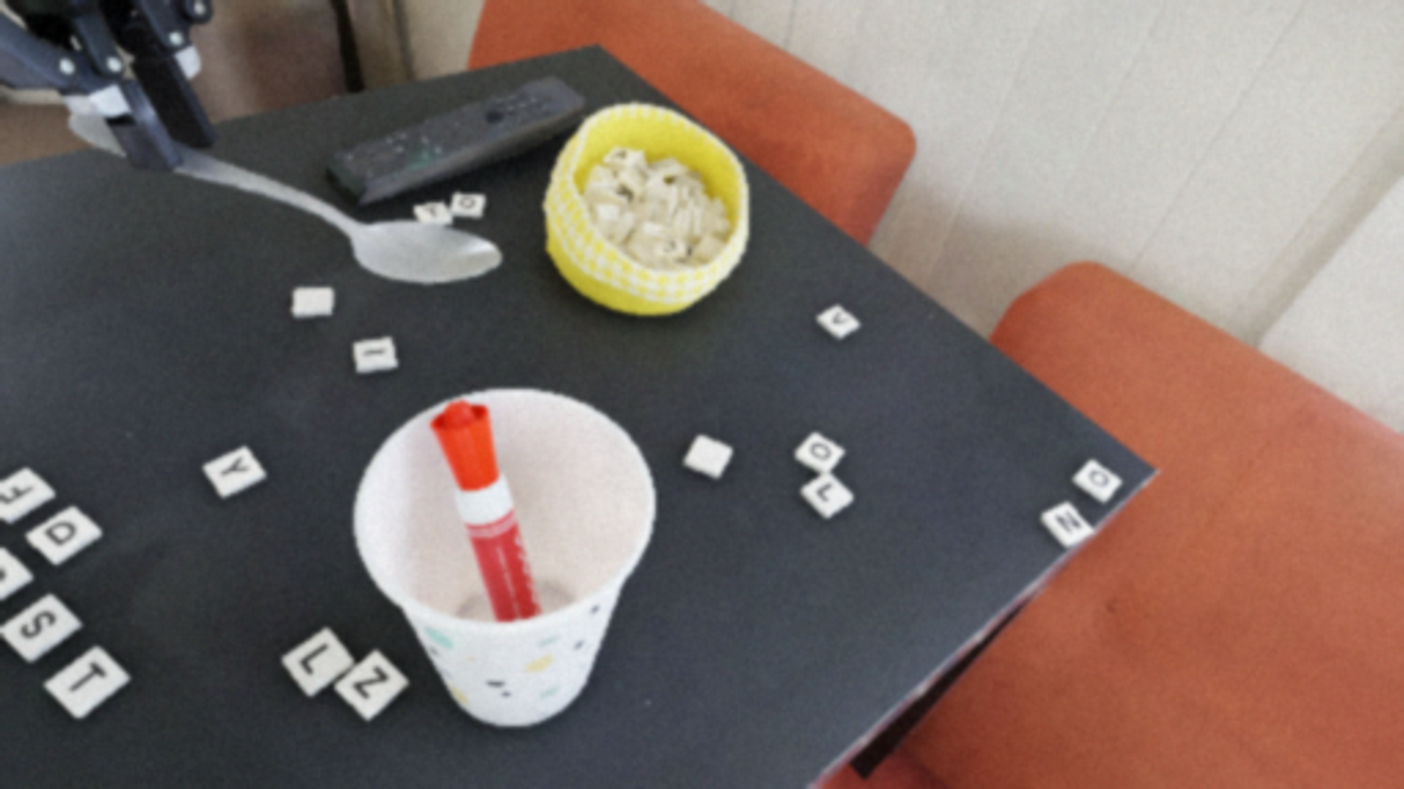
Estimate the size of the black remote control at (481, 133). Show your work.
True span ~ 18.1 cm
Opposite edges: (332, 187), (583, 97)
Span in pixels = sqrt((583 - 332)**2 + (187 - 97)**2) = 267 px
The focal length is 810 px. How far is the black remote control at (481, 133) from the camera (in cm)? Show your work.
Depth = focal length * true span / span in pixels = 810 * 18.1 / 267 = 54.9 cm
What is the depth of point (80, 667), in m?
0.297
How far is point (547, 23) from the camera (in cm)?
93.2
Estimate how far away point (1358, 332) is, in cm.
58.0
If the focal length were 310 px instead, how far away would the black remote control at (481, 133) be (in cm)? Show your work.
Depth = focal length * true span / span in pixels = 310 * 18.1 / 267 = 21.0 cm
